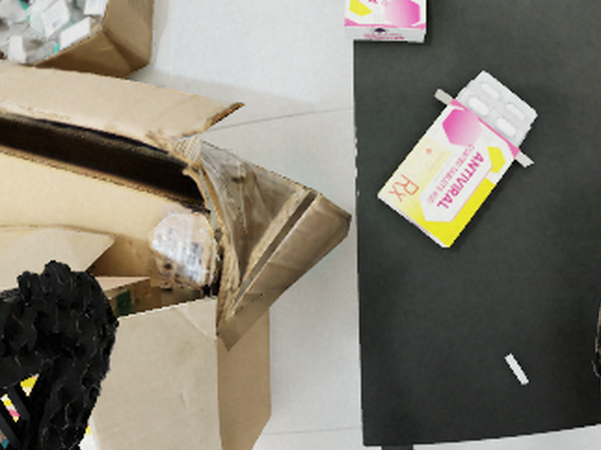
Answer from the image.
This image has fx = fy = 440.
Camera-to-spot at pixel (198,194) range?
roughly 368 mm

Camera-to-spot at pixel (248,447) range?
roughly 631 mm

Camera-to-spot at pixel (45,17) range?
roughly 723 mm

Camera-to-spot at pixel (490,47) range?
roughly 366 mm

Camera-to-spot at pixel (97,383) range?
roughly 73 mm

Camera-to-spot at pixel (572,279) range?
roughly 344 mm

